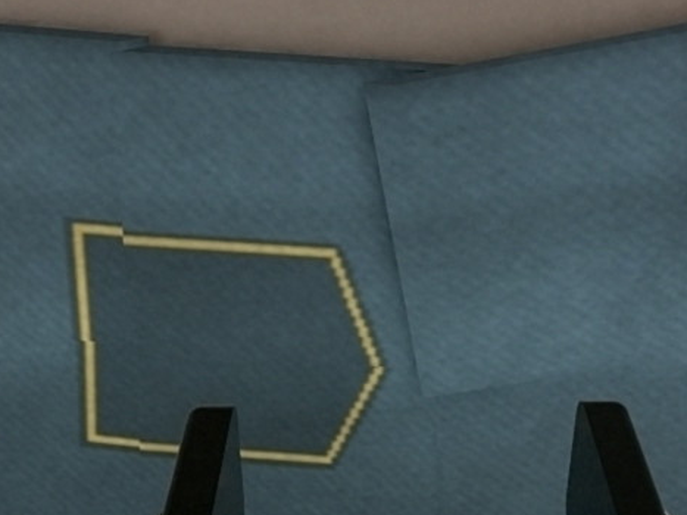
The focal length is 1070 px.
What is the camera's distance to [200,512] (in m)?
0.12

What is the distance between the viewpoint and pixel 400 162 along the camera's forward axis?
9.46 inches

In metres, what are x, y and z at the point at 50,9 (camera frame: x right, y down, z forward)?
(-0.063, -0.053, 0.241)

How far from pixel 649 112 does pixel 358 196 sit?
67mm

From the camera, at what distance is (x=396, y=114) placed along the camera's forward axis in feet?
0.77

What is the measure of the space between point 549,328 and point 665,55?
2.70 inches

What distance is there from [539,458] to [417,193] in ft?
0.27

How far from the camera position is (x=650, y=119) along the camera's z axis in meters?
0.23

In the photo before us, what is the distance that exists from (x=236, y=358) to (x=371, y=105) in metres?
0.07

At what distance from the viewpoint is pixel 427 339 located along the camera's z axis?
260mm

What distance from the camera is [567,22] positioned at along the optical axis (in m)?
0.23

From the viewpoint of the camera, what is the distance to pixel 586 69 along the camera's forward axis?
23.1 cm

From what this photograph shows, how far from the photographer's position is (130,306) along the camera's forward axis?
265 mm

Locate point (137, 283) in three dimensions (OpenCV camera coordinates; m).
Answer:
(-0.050, 0.006, 0.262)

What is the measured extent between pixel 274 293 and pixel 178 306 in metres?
0.02

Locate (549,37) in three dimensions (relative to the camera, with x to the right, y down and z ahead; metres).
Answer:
(0.044, -0.047, 0.236)

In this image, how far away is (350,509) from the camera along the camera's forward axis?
0.29 meters

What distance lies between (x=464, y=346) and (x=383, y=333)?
0.02 meters
